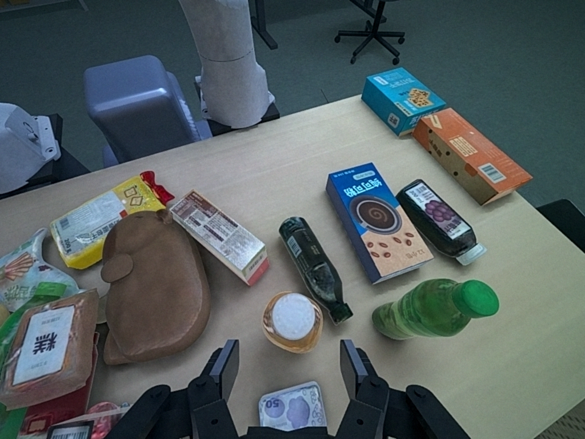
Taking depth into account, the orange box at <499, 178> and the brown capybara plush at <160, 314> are 61 cm apart.
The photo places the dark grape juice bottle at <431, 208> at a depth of 41 cm.
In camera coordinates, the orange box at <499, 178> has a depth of 44 cm.
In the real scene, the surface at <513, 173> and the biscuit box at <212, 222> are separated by 56 cm, point to point.
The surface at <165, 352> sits 30 cm from the camera.
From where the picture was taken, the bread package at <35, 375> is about 25 cm away.
